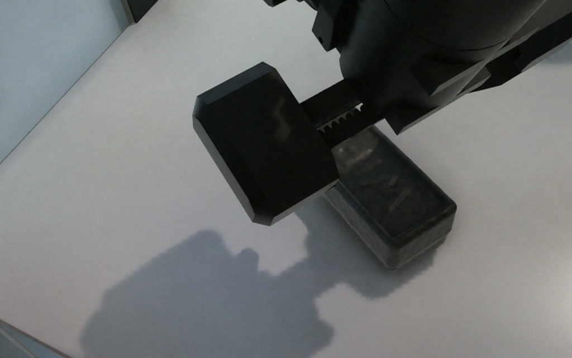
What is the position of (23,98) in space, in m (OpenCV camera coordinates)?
(-0.195, -0.059, 0.452)

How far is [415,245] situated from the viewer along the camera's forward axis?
351 mm

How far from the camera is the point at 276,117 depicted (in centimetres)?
25.1

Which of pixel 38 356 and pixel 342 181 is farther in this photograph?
pixel 38 356

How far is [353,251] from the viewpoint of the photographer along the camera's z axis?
37.6 cm

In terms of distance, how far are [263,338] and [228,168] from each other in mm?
139

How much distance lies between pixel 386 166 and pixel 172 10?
266 millimetres

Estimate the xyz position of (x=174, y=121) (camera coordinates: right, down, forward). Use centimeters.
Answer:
(-8.3, -4.3, 45.5)

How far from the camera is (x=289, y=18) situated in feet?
1.681

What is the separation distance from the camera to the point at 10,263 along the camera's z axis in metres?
0.395

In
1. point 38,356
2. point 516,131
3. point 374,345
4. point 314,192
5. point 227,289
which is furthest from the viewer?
point 38,356

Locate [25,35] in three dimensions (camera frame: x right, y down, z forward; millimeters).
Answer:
(-186, -102, 436)

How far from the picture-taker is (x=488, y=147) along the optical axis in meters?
0.413

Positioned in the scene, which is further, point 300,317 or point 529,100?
point 529,100

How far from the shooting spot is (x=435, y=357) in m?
0.333

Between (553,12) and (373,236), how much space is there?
15.1cm

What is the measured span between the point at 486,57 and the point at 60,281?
291 mm

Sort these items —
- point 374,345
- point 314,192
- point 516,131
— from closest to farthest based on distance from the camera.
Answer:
point 314,192
point 374,345
point 516,131

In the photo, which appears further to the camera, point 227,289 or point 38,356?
point 38,356

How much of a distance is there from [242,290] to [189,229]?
0.058m

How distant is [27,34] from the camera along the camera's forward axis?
1.432 feet

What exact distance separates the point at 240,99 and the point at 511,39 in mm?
107

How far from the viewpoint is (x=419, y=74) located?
0.721 ft
